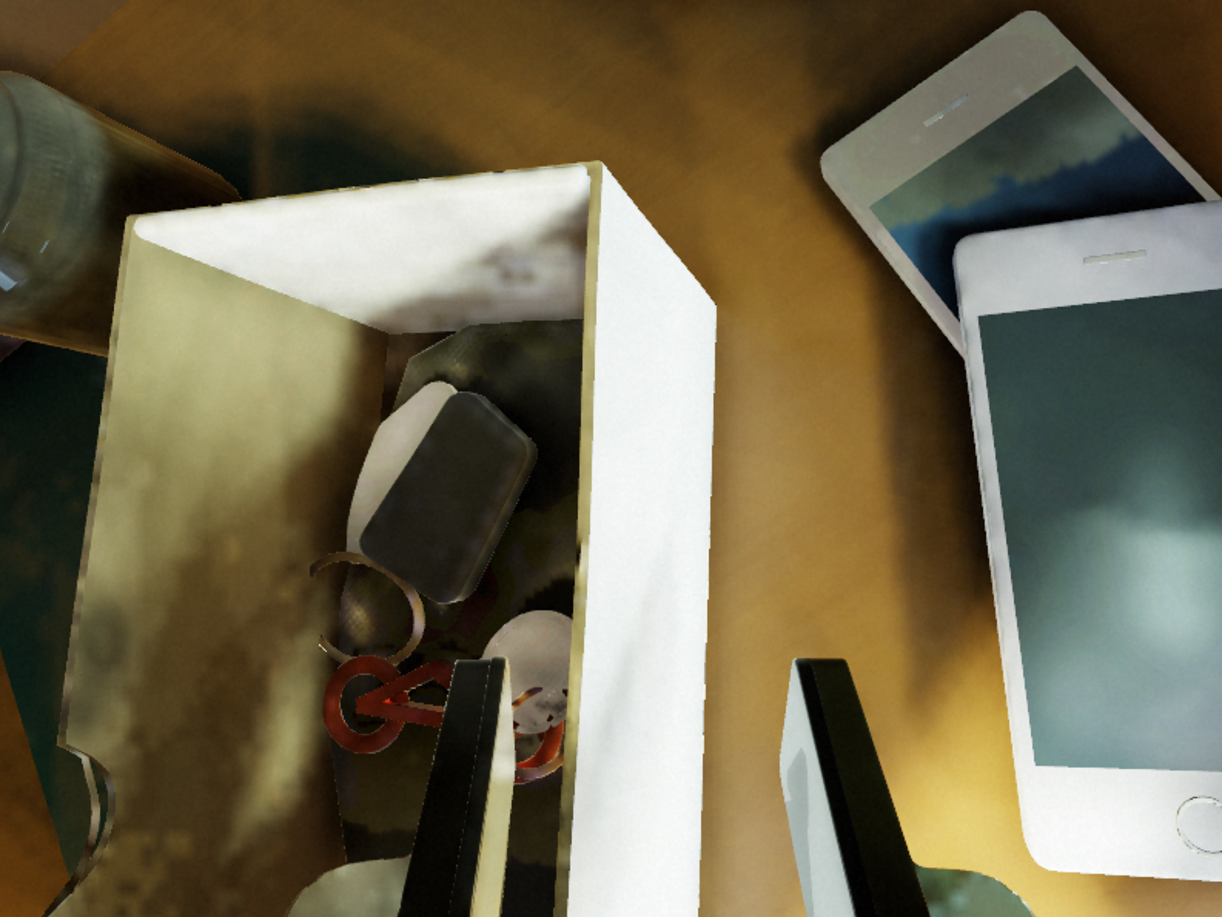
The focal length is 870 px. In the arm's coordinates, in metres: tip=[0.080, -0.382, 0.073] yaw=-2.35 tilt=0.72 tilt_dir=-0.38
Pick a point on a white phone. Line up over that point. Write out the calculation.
White phone: at (1094, 464)
Going straight down, the gripper lands at: (731, 641)
Offset right in the picture ≈ 0.067 m
Offset up in the picture ≈ 0.034 m
Picture right, in the arm's axes = (cos(yaw), sin(yaw)) = (cos(-2.35), sin(-2.35)) = (-0.703, -0.711)
Picture up, in the arm's axes = (-sin(yaw), cos(yaw)) = (0.711, -0.703)
Move = offset right × picture right + offset up × picture up = 0.067 × (-0.703, -0.711) + 0.034 × (0.711, -0.703) = (-0.023, -0.072) m
Goal = tip + move = (0.080, -0.382) + (-0.023, -0.072) = (0.057, -0.454) m
Distance to move = √((-0.023)² + (-0.072)²) = 0.076 m
Lined up before moving (within 0.02 m)? 0.076 ≥ 0.02, so no
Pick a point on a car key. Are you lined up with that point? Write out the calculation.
Car key: at (446, 500)
Going straight down, the gripper lands at: (731, 641)
Offset right in the picture ≈ -0.054 m
Offset up in the picture ≈ 0.029 m
Picture right, in the arm's axes = (cos(yaw), sin(yaw)) = (cos(-2.35), sin(-2.35)) = (-0.703, -0.711)
Picture up, in the arm's axes = (-sin(yaw), cos(yaw)) = (0.711, -0.703)
Move = offset right × picture right + offset up × picture up = -0.054 × (-0.703, -0.711) + 0.029 × (0.711, -0.703) = (0.059, 0.018) m
Goal = tip + move = (0.080, -0.382) + (0.059, 0.018) = (0.139, -0.364) m
Distance to move = √(0.059² + 0.018²) = 0.062 m
Lined up (within 0.02 m)? 0.062 ≥ 0.02, so no
